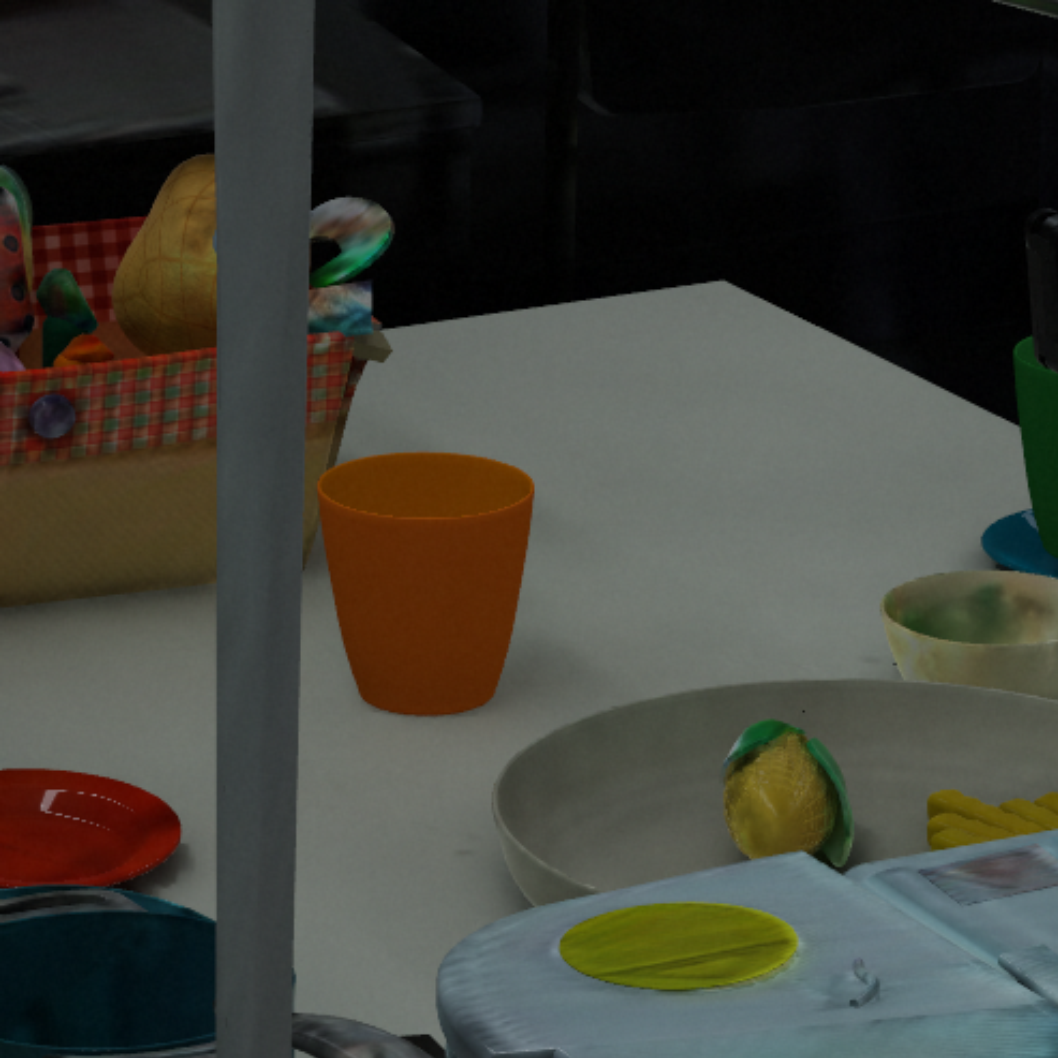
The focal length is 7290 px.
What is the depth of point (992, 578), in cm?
267.0
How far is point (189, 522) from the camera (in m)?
2.727
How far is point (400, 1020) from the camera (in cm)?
234.3
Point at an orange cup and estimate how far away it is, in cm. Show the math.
Location: (464, 554)
Endpoints: (330, 584), (521, 584)
Size in pixels = 521 − 330 = 191 px
Physical size ≈ 6.8 cm
Depth = focal length × physical size ÷ size in pixels = 7290 × 6.8 ÷ 191 = 259.5 cm
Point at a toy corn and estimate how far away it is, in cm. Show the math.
Location: (771, 812)
Endpoints: (723, 786), (847, 796)
Size in pixels = √((847 − 723)² + (796 − 786)²) = 124 px
Physical size ≈ 4.2 cm
Depth = focal length × physical size ÷ size in pixels = 7290 × 4.2 ÷ 124 = 246.9 cm
